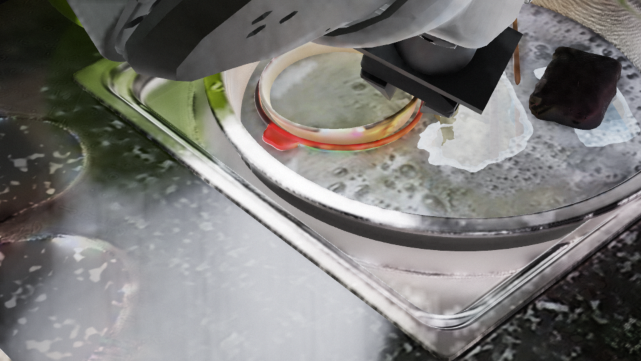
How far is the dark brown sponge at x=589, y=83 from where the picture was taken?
Looks like 43.1 inches.

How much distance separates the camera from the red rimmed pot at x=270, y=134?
42.1 inches or so.

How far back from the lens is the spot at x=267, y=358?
34.2 inches from the camera.

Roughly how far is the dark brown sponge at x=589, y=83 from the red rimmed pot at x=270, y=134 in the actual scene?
roughly 9.3 inches

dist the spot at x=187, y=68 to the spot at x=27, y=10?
Around 27.2 inches.

